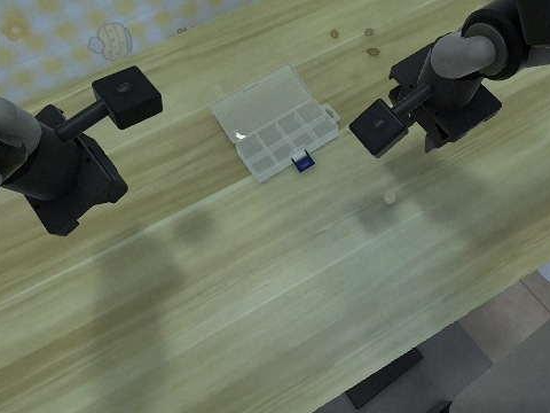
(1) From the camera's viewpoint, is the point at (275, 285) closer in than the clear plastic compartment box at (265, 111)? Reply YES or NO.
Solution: YES
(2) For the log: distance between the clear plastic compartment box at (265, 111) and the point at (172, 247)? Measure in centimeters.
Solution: 23.4 centimetres
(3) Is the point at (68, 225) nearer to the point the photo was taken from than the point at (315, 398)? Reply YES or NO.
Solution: YES
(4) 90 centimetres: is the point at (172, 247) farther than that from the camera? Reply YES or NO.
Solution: NO
